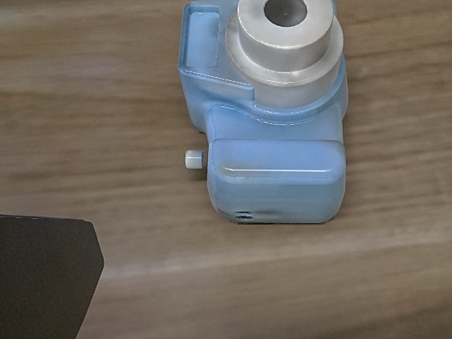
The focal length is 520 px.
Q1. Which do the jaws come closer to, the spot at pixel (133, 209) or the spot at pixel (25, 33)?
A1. The spot at pixel (133, 209)

